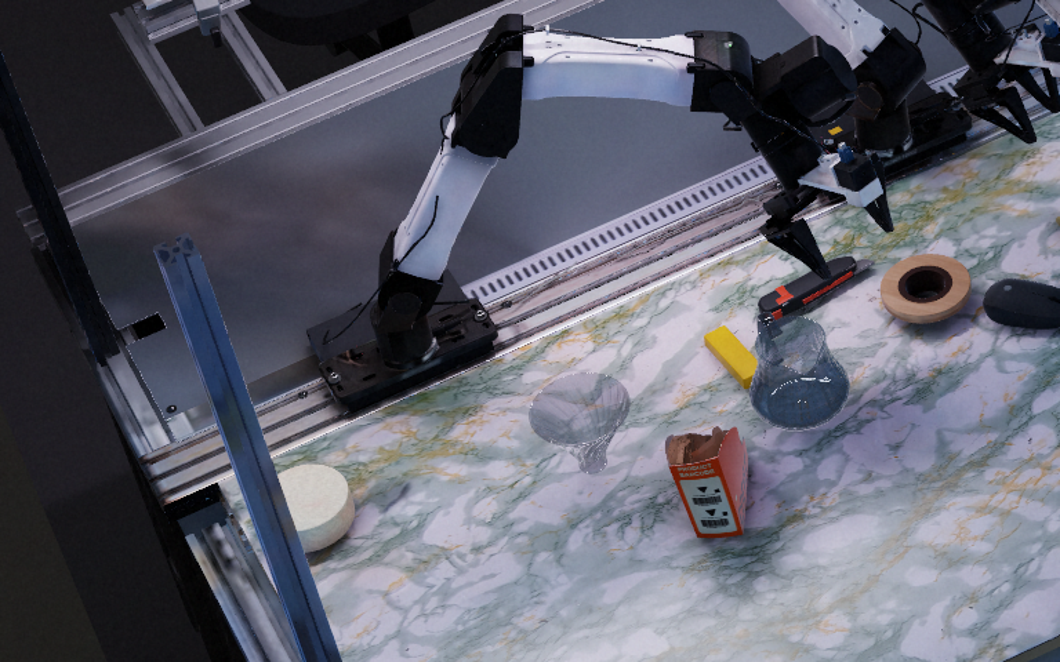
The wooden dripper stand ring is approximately 0.10 metres in width.
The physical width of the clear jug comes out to 0.10 metres.
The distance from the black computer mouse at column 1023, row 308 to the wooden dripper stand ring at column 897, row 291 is 0.14 metres.
